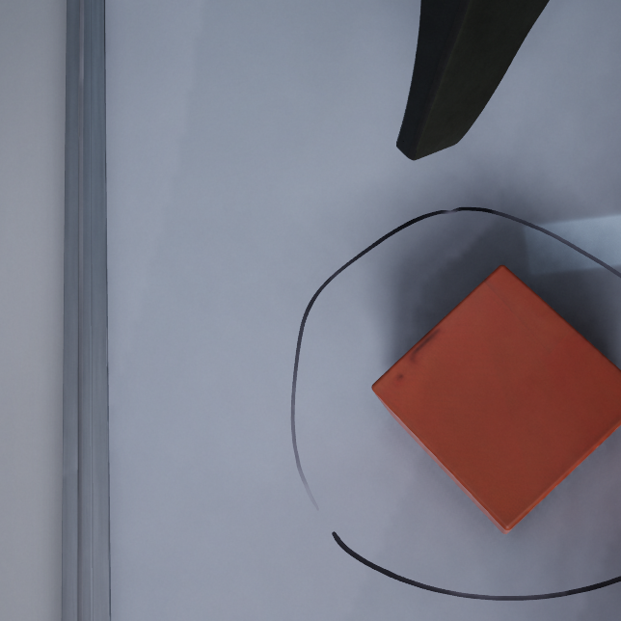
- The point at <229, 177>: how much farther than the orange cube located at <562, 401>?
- Just about 93 mm.
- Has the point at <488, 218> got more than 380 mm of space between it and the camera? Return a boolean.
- False
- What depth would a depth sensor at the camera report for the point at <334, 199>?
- It's roughly 301 mm from the lens.
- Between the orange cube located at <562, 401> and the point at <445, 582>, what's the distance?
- Somewhere around 75 mm.
